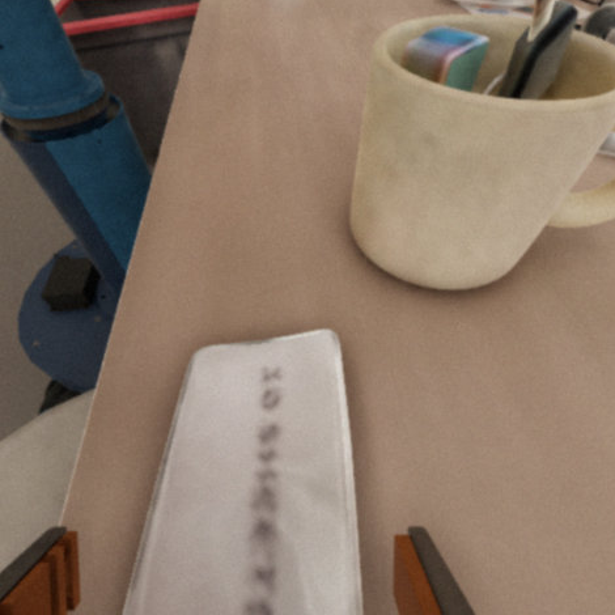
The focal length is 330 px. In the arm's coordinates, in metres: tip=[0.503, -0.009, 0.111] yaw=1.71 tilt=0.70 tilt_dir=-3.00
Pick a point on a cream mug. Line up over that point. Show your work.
Cream mug: at (441, 217)
Where the gripper would land: (247, 560)
Gap right in the picture ≈ 0.068 m
Gap up in the picture ≈ 0.107 m
Picture right, in the arm's axes = (cos(yaw), sin(yaw)) = (cos(1.71), sin(1.71)) = (-0.139, 0.990)
Picture up, in the arm's axes = (-sin(yaw), cos(yaw)) = (-0.990, -0.139)
Move = gap right · picture right + gap up · picture up = 0.068 · (-0.139, 0.990) + 0.107 · (-0.990, -0.139) = (-0.115, 0.052) m
Target = tip + move = (0.503, -0.009) + (-0.115, 0.052) = (0.388, 0.043) m
Length of the move = √((-0.115)² + 0.052²) = 0.126 m
Lined up already (within 0.02 m)? 0.126 ≥ 0.02, so no
